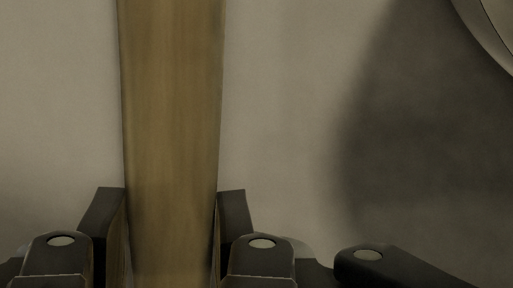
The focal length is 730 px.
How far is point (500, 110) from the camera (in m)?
0.213
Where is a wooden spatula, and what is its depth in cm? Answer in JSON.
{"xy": [184, 17], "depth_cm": 16.8}
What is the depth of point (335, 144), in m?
0.214
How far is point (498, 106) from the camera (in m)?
0.212
